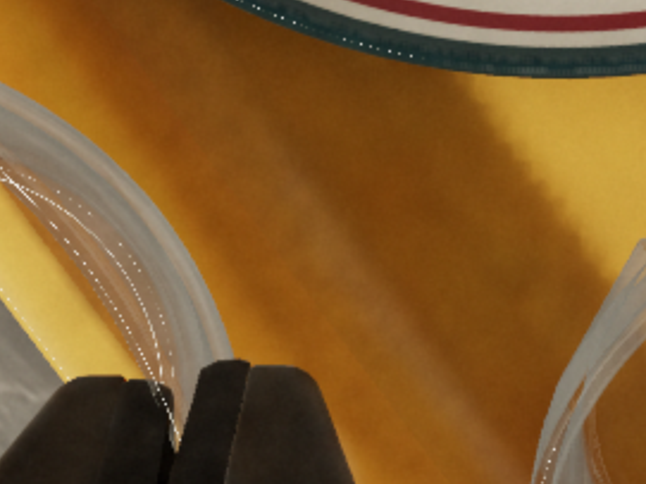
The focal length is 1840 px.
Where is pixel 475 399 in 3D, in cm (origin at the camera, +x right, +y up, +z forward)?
(2.3, -2.4, 28.3)

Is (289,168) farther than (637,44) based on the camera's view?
Yes

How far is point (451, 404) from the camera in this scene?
0.282 m

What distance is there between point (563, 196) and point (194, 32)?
0.199ft

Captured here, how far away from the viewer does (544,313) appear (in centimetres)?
28.1

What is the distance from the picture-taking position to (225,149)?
0.276 meters

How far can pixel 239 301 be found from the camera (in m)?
0.261

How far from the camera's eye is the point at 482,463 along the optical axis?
28.2 centimetres

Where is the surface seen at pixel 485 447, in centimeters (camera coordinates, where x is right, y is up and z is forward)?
(2.5, -3.2, 28.3)

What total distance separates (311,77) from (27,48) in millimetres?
48

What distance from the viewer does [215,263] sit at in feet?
0.861

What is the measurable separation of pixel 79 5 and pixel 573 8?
0.076 metres

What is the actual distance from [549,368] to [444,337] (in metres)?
0.017

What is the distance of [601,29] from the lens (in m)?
0.233

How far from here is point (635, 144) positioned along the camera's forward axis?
0.276m

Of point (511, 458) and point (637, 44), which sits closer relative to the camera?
point (637, 44)

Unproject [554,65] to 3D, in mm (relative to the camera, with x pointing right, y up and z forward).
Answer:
(29, 22, 231)

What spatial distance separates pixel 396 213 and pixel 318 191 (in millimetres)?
12

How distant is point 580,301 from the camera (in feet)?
0.918

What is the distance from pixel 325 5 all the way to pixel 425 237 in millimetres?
57
